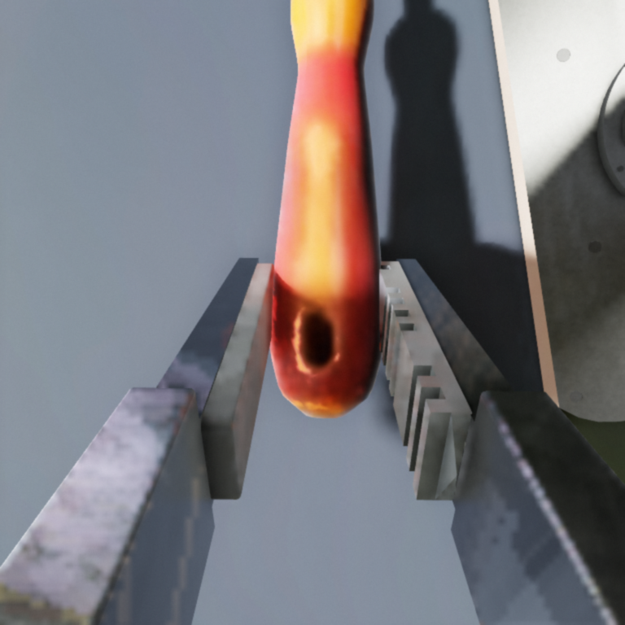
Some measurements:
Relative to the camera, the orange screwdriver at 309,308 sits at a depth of 0.070 metres.
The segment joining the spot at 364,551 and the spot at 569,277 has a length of 0.429 metres.
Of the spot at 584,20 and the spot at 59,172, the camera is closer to the spot at 59,172.
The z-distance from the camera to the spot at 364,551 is 0.125 metres.
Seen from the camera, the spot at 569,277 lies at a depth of 0.454 metres.
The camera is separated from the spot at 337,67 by 0.074 metres.
